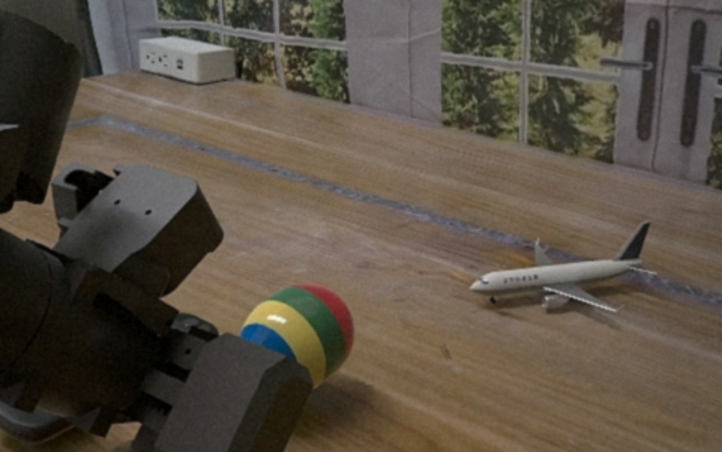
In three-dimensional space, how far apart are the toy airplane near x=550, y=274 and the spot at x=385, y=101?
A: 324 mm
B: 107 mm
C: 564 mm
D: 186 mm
C: 564 mm
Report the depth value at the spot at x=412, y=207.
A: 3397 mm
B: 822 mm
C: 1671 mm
B: 822 mm
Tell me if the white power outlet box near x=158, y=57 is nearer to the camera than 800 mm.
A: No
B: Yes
A: No
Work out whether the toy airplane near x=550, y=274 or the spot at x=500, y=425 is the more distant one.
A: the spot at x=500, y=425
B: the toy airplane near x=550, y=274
B: the toy airplane near x=550, y=274
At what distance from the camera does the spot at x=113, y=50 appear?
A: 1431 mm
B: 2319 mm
A: 1431 mm
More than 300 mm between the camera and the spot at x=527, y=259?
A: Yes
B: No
A: Yes
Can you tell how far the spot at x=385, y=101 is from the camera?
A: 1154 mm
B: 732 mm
A: 1154 mm
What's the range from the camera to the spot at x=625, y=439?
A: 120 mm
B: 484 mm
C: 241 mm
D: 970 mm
B: 484 mm
